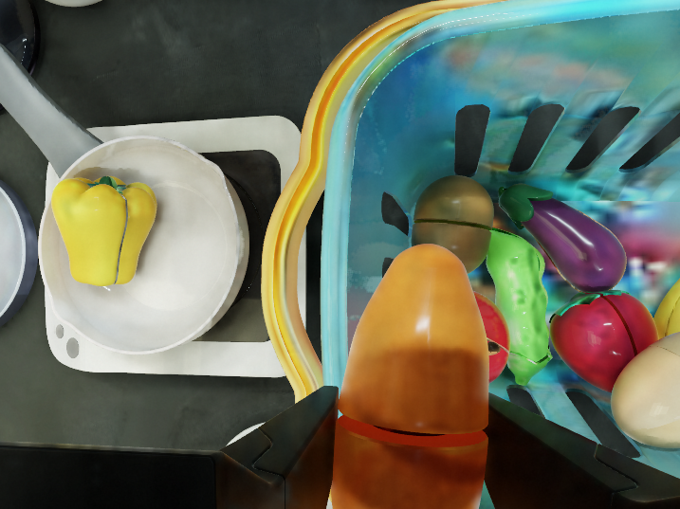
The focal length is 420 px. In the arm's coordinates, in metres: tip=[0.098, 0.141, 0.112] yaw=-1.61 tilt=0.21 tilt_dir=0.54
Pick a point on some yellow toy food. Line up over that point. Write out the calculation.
Yellow toy food: pixel (102, 212)
Spot straight below the gripper: (404, 337)
Offset right in the picture ≈ -0.151 m
Offset up in the picture ≈ 0.061 m
Picture right, in the arm's axes = (cos(yaw), sin(yaw)) = (cos(-1.61), sin(-1.61)) = (-0.039, -0.999)
Picture up, in the arm's axes = (-sin(yaw), cos(yaw)) = (0.999, -0.039)
Move = offset right × picture right + offset up × picture up = -0.151 × (-0.039, -0.999) + 0.061 × (0.999, -0.039) = (0.067, 0.148) m
Goal = tip + move = (0.098, 0.141) + (0.067, 0.148) = (0.165, 0.289) m
Distance to move = √(0.067² + 0.148²) = 0.162 m
Lined up already (within 0.02 m)? 0.162 ≥ 0.02, so no
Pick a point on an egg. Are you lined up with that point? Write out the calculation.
Egg: pixel (677, 392)
Spot straight below the gripper: (404, 337)
Offset right in the picture ≈ 0.108 m
Offset up in the picture ≈ -0.007 m
Picture right, in the arm's axes = (cos(yaw), sin(yaw)) = (cos(-1.61), sin(-1.61)) = (-0.039, -0.999)
Picture up, in the arm's axes = (-sin(yaw), cos(yaw)) = (0.999, -0.039)
Move = offset right × picture right + offset up × picture up = 0.108 × (-0.039, -0.999) + (-0.007) × (0.999, -0.039) = (-0.011, -0.108) m
Goal = tip + move = (0.098, 0.141) + (-0.011, -0.108) = (0.087, 0.033) m
Distance to move = √((-0.011)² + (-0.108)²) = 0.109 m
Lined up (within 0.02 m)? 0.109 ≥ 0.02, so no
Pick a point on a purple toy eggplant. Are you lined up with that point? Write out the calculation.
Purple toy eggplant: pixel (578, 256)
Spot straight below the gripper: (404, 337)
Offset right in the picture ≈ 0.089 m
Offset up in the picture ≈ 0.049 m
Picture right, in the arm's axes = (cos(yaw), sin(yaw)) = (cos(-1.61), sin(-1.61)) = (-0.039, -0.999)
Picture up, in the arm's axes = (-sin(yaw), cos(yaw)) = (0.999, -0.039)
Move = offset right × picture right + offset up × picture up = 0.089 × (-0.039, -0.999) + 0.049 × (0.999, -0.039) = (0.045, -0.091) m
Goal = tip + move = (0.098, 0.141) + (0.045, -0.091) = (0.143, 0.050) m
Distance to move = √(0.045² + (-0.091)²) = 0.102 m
Lined up (within 0.02 m)? 0.102 ≥ 0.02, so no
